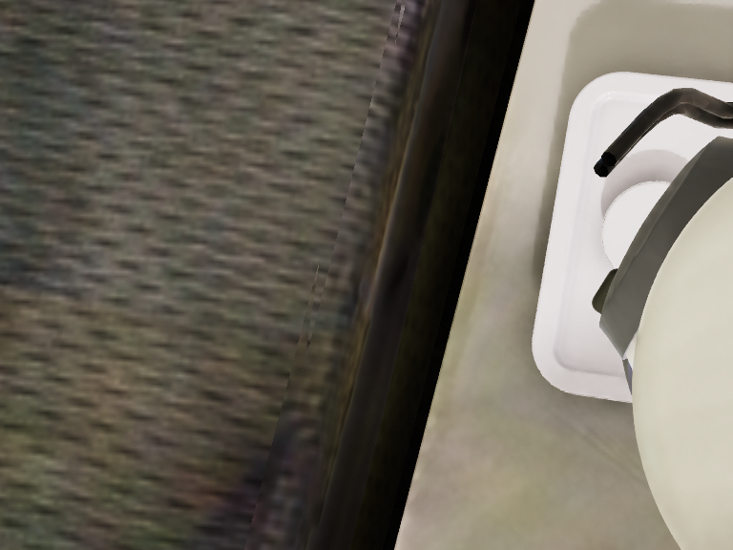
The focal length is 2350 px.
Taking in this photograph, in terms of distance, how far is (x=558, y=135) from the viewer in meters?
1.18

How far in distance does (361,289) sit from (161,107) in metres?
0.15

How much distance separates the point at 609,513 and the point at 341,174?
24.6cm

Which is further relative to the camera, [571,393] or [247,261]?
[247,261]

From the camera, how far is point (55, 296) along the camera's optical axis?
1256 millimetres

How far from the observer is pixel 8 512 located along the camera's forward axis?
1.23 meters

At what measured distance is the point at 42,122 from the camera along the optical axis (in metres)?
1.29

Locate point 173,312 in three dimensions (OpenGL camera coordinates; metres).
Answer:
(-0.102, -0.020, -1.242)

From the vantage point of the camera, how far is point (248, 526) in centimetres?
122.9

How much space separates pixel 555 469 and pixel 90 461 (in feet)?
0.82

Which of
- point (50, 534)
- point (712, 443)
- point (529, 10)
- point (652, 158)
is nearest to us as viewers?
point (712, 443)

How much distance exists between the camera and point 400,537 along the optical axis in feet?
3.81

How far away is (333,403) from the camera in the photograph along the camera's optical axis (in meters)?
1.27

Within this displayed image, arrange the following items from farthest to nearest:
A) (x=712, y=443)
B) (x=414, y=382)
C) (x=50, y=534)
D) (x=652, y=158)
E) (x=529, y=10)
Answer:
(x=529, y=10) → (x=414, y=382) → (x=50, y=534) → (x=652, y=158) → (x=712, y=443)

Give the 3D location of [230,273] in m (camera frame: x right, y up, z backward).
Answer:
(-0.072, 0.001, -1.247)

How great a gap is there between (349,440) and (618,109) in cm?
27.7

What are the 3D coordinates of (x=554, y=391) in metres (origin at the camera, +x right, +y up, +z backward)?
(0.092, -0.057, -1.155)

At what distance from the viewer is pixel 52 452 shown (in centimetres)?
123.0

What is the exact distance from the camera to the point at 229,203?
4.119 ft

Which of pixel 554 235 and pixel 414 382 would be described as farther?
pixel 414 382

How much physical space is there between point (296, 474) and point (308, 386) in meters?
0.05

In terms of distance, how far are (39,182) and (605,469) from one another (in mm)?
355

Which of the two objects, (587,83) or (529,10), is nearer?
(587,83)
